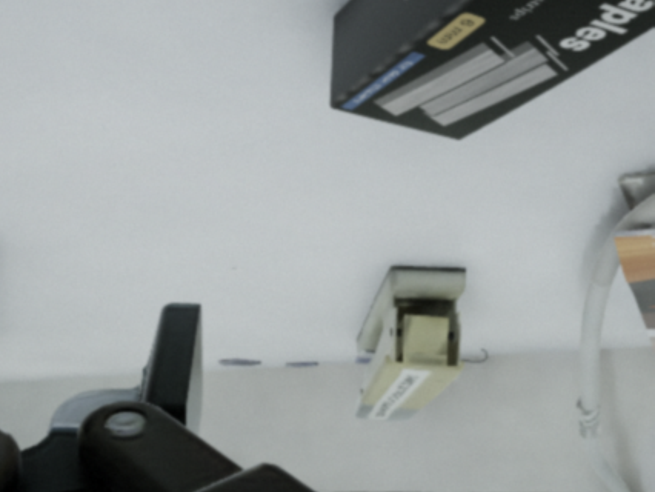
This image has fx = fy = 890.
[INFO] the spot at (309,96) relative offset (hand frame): left by 1.7 cm / up by 1.9 cm / forward by 12.8 cm
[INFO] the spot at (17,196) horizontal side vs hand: left
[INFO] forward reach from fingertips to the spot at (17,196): 20.4 cm
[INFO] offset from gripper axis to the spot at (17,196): left by 13.6 cm / down by 3.9 cm
